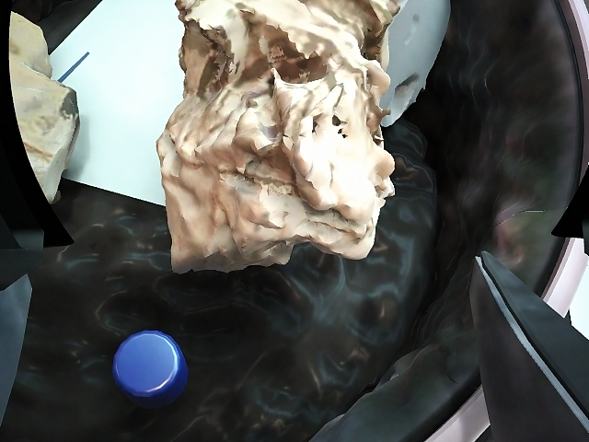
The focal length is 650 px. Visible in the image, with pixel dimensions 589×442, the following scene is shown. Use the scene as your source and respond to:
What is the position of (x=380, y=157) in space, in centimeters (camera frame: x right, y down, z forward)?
(2.0, -1.5, 14.9)

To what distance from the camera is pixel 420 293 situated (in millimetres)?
213

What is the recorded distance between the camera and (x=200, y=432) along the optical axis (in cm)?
19.0

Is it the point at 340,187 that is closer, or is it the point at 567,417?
the point at 567,417

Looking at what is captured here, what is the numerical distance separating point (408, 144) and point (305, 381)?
9.6 centimetres

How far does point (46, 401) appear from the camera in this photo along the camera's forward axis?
19.0 cm

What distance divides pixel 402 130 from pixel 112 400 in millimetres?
137

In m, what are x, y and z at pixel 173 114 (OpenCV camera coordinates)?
(-0.031, -0.027, 0.165)

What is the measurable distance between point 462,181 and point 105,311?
4.72 inches

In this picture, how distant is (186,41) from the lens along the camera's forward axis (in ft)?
0.510

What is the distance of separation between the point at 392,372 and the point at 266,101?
0.074m

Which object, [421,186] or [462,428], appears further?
[421,186]

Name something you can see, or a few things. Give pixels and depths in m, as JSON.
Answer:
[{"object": "blue cap", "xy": [147, 356], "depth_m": 0.166}, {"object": "crumpled paper trash", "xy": [237, 203], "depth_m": 0.141}]

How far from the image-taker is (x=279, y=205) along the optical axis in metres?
0.136

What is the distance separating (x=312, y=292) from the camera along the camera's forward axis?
0.205 meters

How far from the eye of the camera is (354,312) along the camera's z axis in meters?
0.206

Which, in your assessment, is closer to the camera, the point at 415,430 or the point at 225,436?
the point at 415,430

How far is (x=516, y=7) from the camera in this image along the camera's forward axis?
18.0 cm
